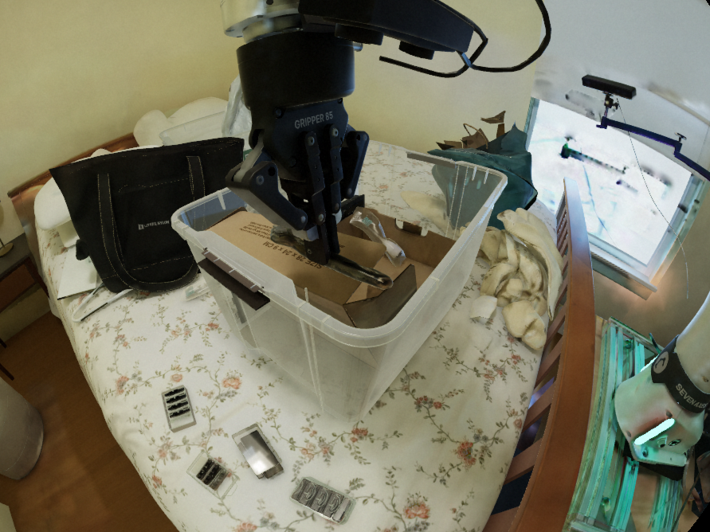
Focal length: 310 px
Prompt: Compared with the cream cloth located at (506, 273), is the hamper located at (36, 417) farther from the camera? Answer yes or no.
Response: Yes.

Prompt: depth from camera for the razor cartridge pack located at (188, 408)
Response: Approximately 398 millimetres.

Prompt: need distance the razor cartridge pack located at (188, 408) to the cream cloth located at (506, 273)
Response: They're about 676 millimetres apart.

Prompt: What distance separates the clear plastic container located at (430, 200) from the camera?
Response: 693 millimetres, roughly.

